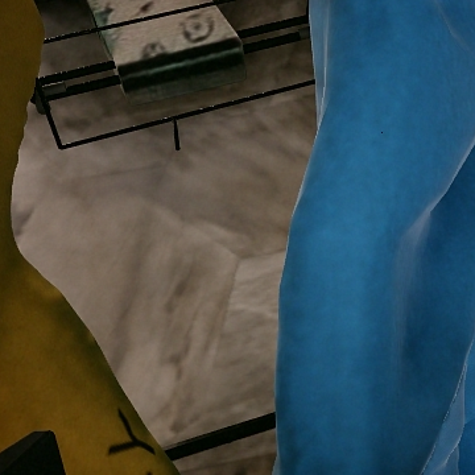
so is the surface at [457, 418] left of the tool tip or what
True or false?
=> false
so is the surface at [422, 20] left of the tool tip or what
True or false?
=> false
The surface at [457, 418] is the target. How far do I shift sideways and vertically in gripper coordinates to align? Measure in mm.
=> right by 63 millimetres, then down by 174 millimetres
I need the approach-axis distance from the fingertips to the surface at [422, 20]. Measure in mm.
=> 47 millimetres
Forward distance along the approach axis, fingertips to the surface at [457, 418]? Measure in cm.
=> 21.4 centimetres
